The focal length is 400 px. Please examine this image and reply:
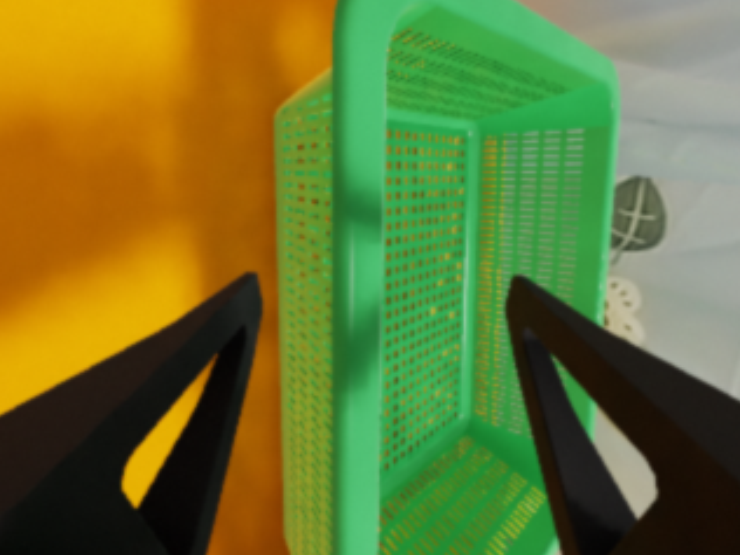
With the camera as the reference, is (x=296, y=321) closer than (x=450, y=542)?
Yes

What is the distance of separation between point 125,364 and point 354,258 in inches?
2.51

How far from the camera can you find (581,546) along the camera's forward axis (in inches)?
3.54

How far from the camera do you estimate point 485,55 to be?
17.2 centimetres

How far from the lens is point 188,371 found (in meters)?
0.08

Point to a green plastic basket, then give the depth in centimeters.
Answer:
(476, 99), 24.5 centimeters

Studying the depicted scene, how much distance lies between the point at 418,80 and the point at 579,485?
0.605ft

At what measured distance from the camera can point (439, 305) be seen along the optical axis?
332 mm

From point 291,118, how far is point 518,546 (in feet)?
1.02

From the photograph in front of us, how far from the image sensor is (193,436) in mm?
100

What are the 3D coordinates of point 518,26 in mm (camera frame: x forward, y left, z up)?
(156, -65, 111)

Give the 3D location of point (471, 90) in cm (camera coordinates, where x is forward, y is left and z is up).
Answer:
(22.3, -6.2, 11.6)

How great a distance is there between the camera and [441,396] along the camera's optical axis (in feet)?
1.18

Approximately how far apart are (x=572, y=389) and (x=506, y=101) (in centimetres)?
22.9

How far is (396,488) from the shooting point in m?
0.33

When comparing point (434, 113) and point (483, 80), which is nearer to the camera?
point (483, 80)

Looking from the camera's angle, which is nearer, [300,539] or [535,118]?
[300,539]

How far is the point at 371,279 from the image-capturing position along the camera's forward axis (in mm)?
126
